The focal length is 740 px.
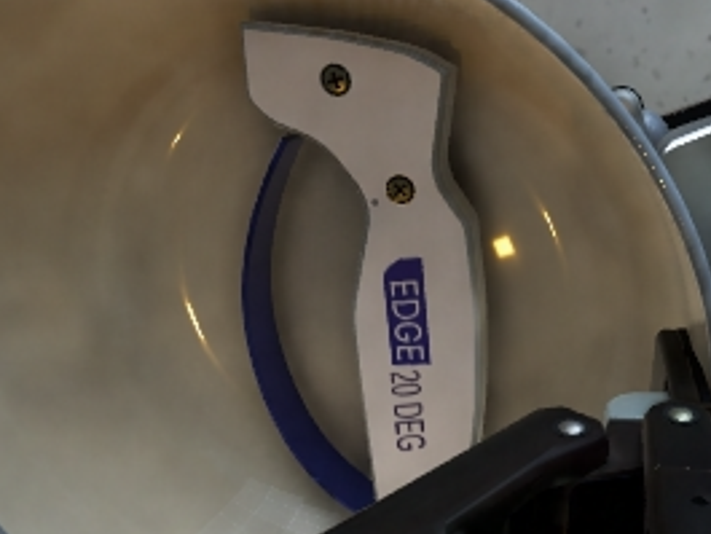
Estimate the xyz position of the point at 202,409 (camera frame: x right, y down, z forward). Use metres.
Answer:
(-0.043, 0.044, 0.242)

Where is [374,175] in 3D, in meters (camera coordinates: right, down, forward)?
(0.006, -0.022, 0.186)

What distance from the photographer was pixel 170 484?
0.230m

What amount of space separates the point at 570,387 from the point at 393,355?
0.165 feet

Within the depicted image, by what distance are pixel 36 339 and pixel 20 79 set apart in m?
0.069

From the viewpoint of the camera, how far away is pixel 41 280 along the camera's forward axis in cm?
21.6

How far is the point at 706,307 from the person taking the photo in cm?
11.7

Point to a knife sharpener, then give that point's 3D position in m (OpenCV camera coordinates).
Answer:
(387, 95), at (0.009, -0.039, 0.179)

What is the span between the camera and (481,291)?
192 mm

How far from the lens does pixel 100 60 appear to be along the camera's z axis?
0.627 feet

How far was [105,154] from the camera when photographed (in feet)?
0.705

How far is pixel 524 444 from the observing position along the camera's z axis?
10.8 centimetres

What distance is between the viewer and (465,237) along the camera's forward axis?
0.601ft
